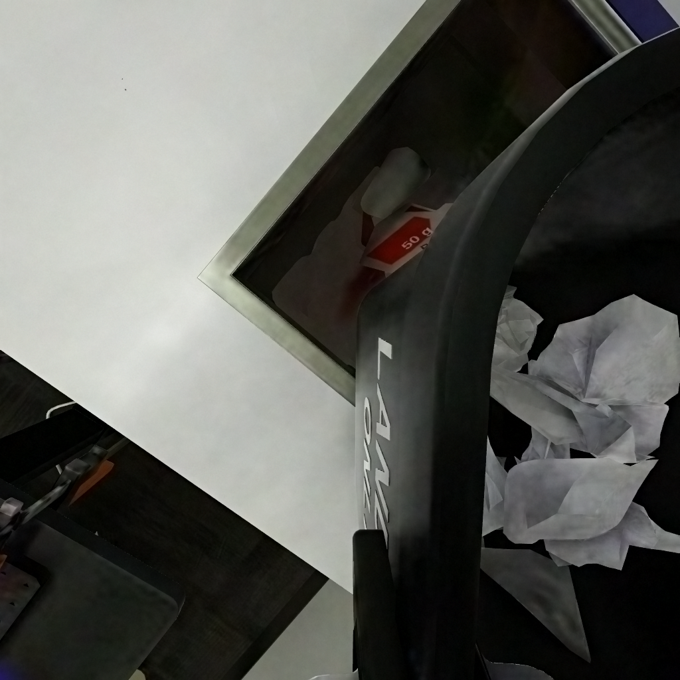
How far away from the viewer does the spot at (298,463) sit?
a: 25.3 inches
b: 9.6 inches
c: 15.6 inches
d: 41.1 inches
b

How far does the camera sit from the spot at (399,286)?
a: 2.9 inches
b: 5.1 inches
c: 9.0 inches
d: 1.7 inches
a

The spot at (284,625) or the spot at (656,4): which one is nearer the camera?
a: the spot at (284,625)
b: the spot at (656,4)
b

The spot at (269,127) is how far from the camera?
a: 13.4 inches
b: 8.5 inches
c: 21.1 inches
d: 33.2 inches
b

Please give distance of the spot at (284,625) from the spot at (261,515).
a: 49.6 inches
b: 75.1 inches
a

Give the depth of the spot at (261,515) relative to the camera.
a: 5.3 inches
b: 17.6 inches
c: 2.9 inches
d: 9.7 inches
d

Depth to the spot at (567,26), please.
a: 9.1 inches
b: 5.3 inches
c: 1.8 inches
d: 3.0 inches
a

